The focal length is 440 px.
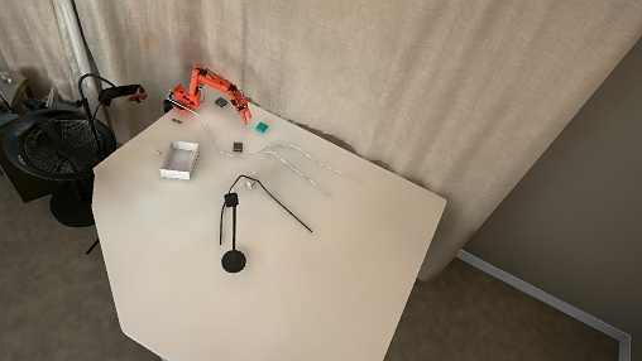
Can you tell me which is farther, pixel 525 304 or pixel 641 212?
pixel 525 304

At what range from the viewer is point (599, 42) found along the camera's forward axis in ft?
4.222

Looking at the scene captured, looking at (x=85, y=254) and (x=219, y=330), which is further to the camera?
(x=85, y=254)

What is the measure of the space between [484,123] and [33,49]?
218.6 cm

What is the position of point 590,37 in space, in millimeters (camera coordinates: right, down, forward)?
(800, -425, 1302)

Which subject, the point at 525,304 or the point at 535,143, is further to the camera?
the point at 525,304

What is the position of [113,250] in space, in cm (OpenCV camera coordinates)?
(-75.0, 25.3, 158.3)

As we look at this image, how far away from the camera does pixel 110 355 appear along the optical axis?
80.79 inches

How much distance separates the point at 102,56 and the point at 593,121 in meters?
2.286

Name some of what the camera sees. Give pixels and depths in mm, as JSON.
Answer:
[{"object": "open rectangular bin", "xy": [175, 160], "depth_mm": 1865}]

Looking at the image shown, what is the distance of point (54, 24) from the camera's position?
2.105m

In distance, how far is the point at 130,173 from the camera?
5.886ft

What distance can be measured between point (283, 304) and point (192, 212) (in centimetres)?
51.7

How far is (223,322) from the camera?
149.2 centimetres

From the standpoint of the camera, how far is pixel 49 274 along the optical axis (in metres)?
2.232

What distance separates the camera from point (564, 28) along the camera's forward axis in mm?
1334

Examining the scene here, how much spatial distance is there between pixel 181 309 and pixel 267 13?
1.172 m

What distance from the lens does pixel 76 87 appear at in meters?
2.378
